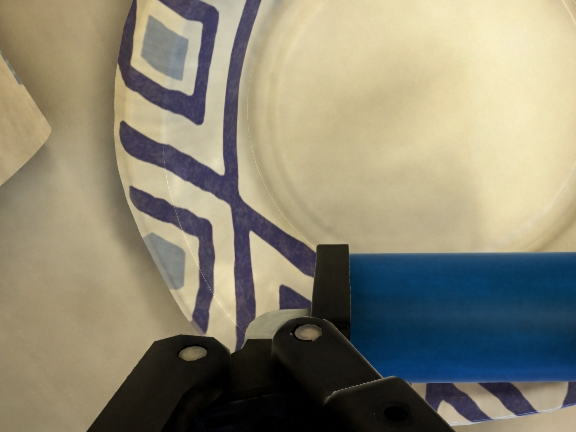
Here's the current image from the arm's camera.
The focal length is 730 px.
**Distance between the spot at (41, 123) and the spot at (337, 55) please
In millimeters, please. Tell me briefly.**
The estimated distance from the spot at (337, 55) to the spot at (41, 123) is 74 mm.

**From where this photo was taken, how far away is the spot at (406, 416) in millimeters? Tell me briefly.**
The distance between the lens and the spot at (406, 416) is 92 mm.

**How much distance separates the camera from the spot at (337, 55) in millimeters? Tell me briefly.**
The camera sees the spot at (337, 55) at a depth of 185 mm.

